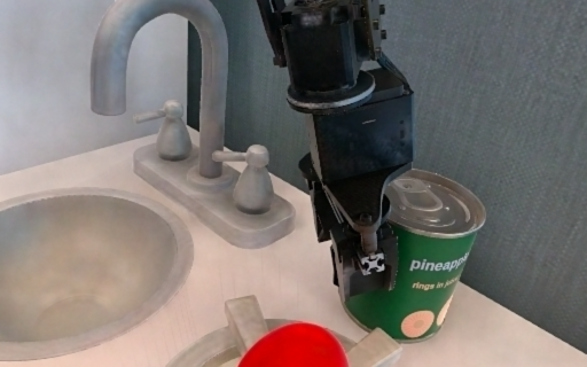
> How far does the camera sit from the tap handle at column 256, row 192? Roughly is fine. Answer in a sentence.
The tap handle at column 256, row 192 appears at a camera distance of 0.33 m.
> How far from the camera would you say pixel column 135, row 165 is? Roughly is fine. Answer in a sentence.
Measured from the camera, pixel column 135, row 165 is 0.40 m away.
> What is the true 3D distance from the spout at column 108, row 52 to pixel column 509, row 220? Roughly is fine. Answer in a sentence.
Measured point to point, the spout at column 108, row 52 and pixel column 509, row 220 are 0.26 m apart.
